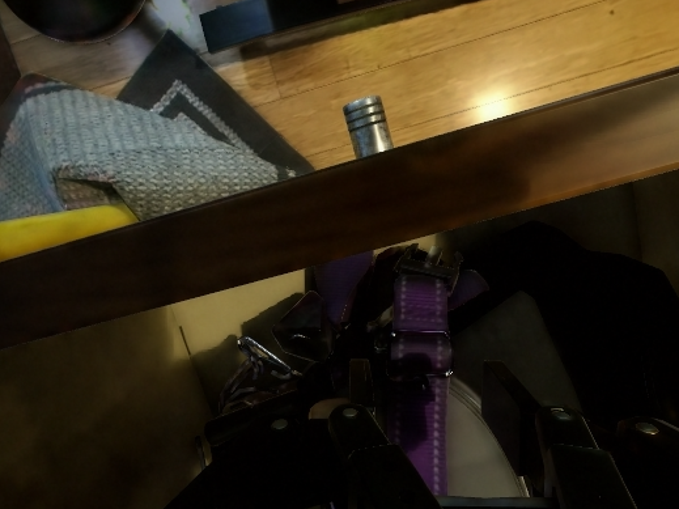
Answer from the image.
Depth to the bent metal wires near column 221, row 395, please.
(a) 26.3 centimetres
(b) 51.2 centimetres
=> a
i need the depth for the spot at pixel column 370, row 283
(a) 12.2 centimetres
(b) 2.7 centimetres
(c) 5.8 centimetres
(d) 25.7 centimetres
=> d
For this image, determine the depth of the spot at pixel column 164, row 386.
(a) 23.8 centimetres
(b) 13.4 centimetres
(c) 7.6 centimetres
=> a
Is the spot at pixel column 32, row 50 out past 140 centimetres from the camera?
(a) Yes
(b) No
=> b
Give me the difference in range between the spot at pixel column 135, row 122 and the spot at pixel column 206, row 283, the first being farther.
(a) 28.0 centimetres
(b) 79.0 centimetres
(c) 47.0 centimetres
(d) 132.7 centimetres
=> b
